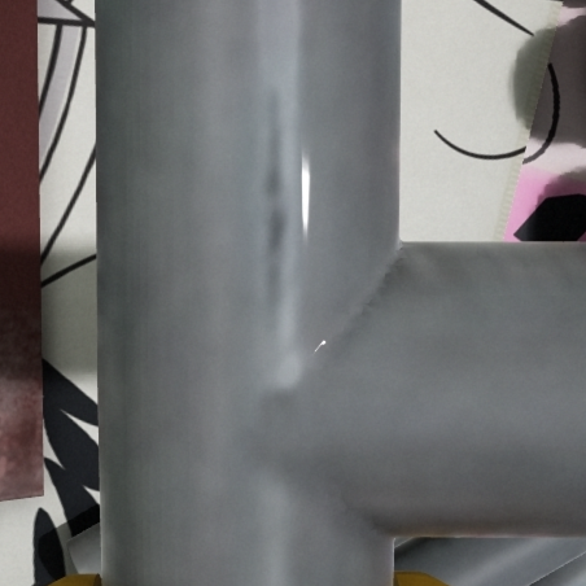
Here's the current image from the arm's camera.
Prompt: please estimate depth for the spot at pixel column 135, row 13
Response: 3.3 inches.

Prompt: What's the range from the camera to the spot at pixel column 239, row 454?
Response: 3.3 inches.

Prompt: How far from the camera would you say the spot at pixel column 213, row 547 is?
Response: 3.4 inches.

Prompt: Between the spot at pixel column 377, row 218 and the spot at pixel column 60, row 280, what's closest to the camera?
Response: The spot at pixel column 377, row 218.

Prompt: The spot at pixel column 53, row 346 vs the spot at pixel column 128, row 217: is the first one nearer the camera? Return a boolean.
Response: False

